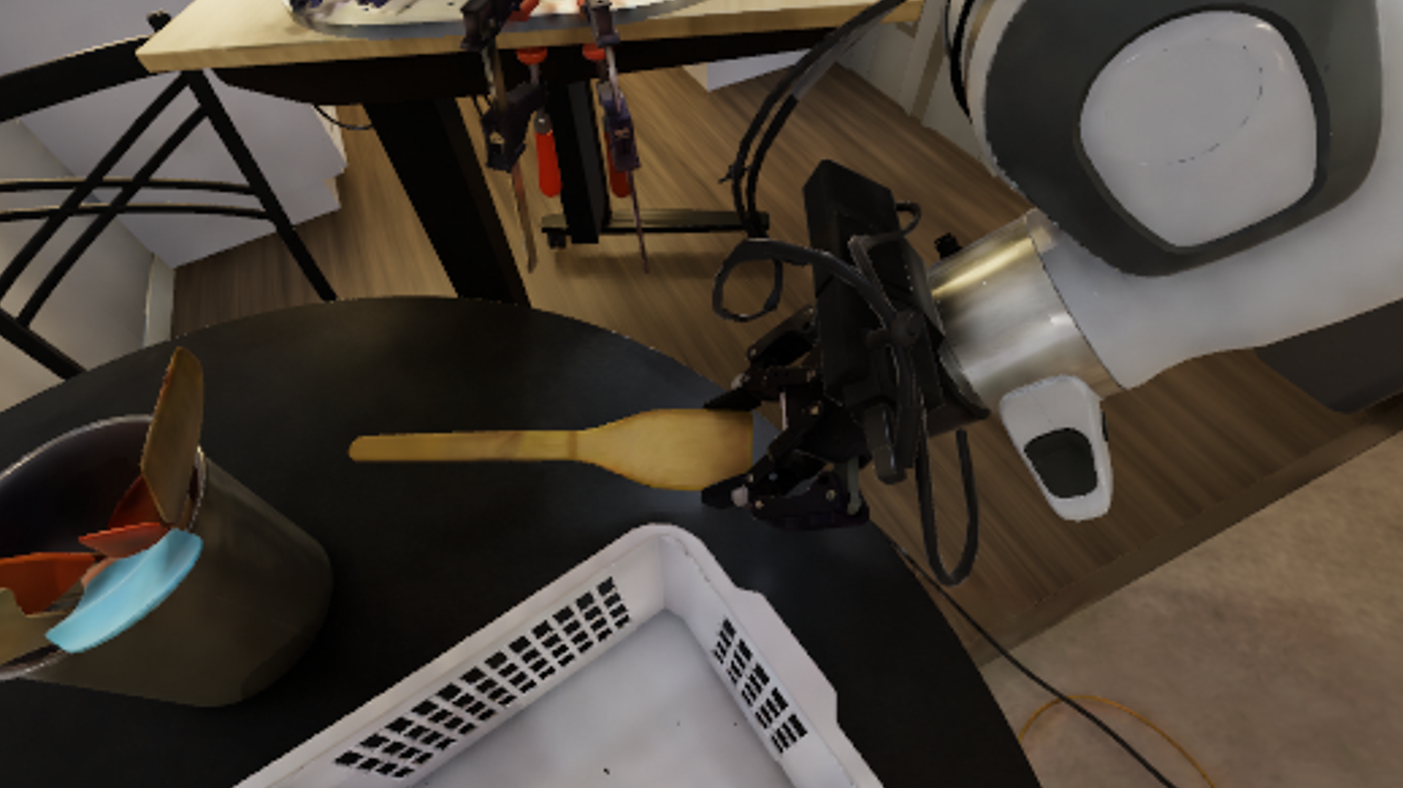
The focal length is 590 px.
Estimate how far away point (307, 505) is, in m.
0.495
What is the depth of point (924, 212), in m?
1.772
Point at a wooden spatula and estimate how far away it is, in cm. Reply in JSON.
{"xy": [169, 469], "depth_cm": 24.4}
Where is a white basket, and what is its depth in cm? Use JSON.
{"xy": [648, 778], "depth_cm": 36.2}
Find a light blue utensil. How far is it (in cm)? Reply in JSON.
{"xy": [153, 572], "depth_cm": 24.7}
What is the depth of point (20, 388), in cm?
114.8
